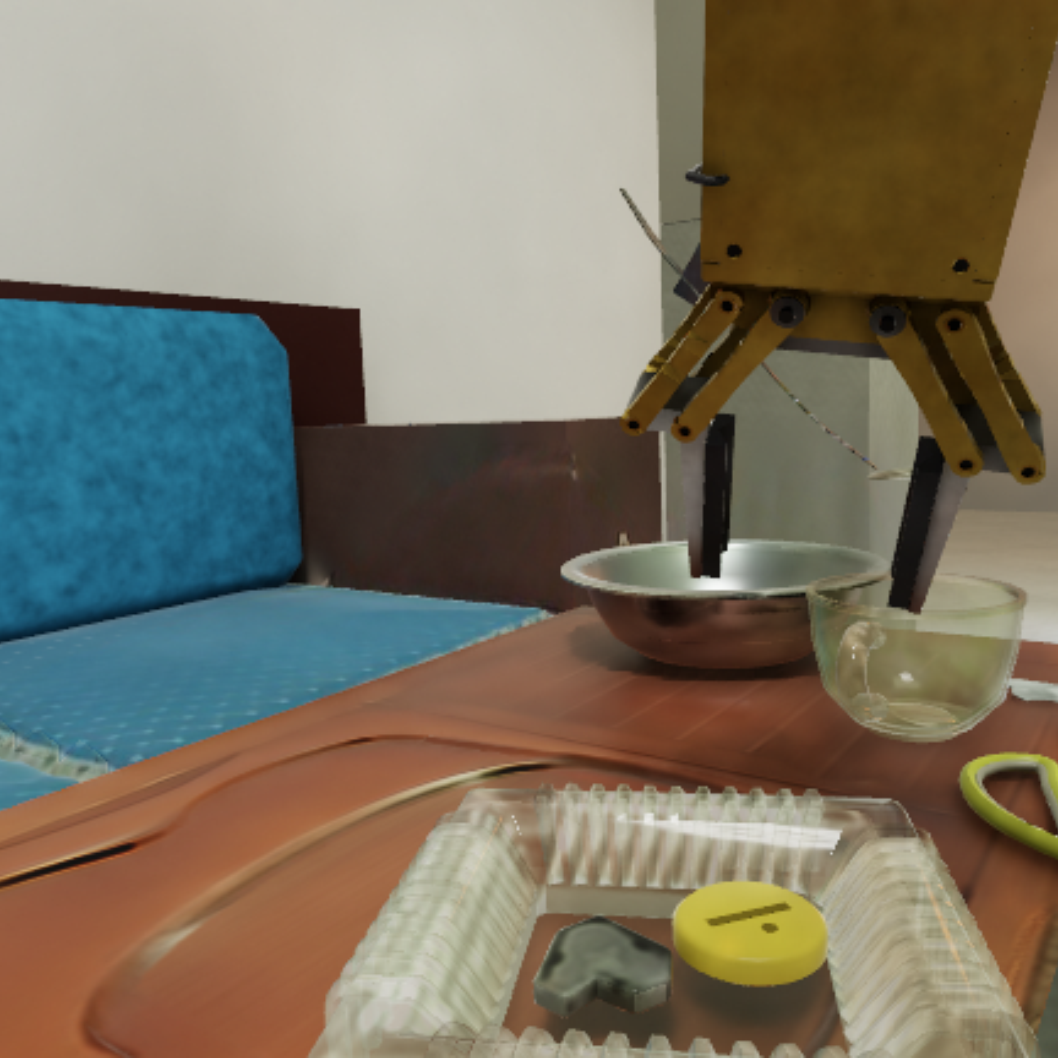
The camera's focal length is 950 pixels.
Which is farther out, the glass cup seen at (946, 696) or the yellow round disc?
the glass cup
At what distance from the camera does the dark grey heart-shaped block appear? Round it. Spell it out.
eleven inches
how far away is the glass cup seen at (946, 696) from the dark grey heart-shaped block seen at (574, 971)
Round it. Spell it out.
eleven inches
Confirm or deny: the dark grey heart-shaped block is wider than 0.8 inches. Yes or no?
yes
